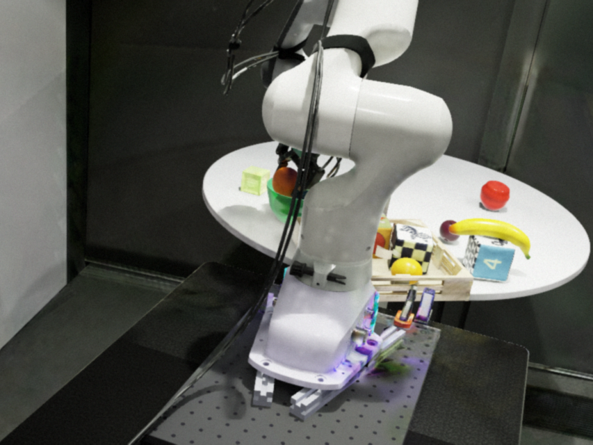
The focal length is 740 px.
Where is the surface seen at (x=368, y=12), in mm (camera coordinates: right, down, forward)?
(94, -277, 979)

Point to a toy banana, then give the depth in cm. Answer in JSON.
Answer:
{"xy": [477, 226], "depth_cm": 158.5}

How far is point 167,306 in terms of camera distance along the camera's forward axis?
123.2cm

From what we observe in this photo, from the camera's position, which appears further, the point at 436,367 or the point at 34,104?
the point at 34,104

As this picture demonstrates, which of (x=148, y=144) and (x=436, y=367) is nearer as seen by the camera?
(x=436, y=367)

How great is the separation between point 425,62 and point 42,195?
1.318 m

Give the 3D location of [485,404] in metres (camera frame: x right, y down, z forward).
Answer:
(0.277, 0.266, 1.085)

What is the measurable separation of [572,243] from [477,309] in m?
0.805

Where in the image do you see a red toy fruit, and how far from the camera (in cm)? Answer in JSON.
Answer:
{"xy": [489, 197], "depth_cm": 194.5}

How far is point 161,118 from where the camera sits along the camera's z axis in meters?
2.617

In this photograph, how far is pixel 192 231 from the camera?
9.056ft

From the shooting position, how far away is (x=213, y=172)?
1.982m

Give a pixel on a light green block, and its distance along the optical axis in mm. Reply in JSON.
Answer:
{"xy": [258, 183], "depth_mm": 1856}

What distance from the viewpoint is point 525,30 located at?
224.5 centimetres

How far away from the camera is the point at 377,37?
3.215ft

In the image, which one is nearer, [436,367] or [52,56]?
[436,367]

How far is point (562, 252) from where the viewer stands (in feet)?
5.835

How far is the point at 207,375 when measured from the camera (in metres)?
1.046

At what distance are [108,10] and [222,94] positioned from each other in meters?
0.472

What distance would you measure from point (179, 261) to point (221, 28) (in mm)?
892
